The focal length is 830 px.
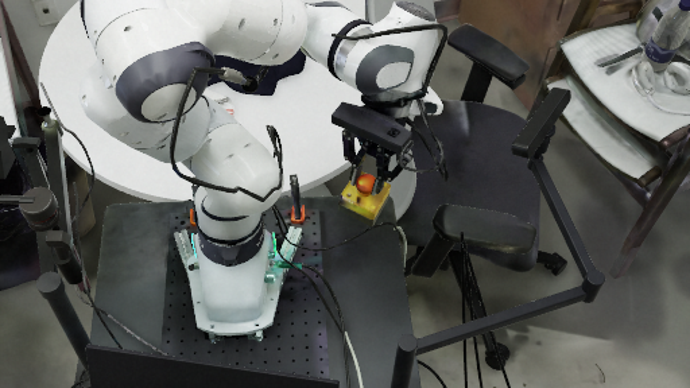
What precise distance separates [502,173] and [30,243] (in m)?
1.34

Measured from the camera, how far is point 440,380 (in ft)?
7.71

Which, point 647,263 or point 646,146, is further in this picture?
point 647,263

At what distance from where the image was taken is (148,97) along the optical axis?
3.123ft

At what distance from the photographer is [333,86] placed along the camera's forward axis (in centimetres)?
201.9

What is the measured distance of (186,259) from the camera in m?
1.60

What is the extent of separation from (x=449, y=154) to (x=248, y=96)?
597mm

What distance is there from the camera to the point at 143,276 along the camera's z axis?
161.3cm

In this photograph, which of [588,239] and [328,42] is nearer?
[328,42]

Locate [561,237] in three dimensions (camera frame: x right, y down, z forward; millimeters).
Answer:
(698, 141, 2665)

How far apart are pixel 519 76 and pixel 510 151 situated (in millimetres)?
207

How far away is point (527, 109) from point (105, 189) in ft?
4.95

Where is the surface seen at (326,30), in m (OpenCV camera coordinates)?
(-0.028, -0.254, 1.280)

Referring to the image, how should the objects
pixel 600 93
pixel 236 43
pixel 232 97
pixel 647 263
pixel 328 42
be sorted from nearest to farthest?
pixel 236 43, pixel 328 42, pixel 232 97, pixel 600 93, pixel 647 263

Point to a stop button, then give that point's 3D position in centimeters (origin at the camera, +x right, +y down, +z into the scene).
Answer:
(365,208), at (3.8, 2.6, 150.2)

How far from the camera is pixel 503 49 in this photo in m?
2.29

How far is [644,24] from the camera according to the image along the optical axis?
2409 mm

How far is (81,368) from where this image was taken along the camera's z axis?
148.4 cm
